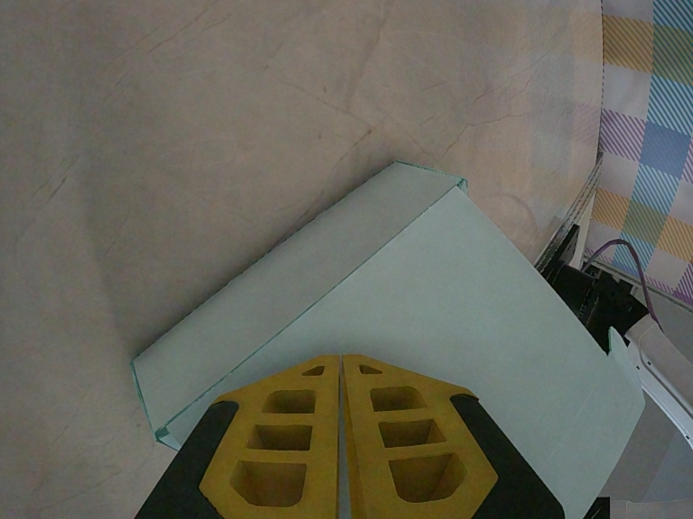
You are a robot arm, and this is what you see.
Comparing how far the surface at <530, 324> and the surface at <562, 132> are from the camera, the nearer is the surface at <530, 324>.
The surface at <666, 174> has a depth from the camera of 42.9 cm.
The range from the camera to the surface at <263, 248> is 14.0 cm.
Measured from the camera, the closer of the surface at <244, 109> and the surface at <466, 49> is the surface at <244, 109>.
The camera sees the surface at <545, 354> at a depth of 11.5 cm.
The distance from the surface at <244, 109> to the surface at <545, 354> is 14.2 cm.
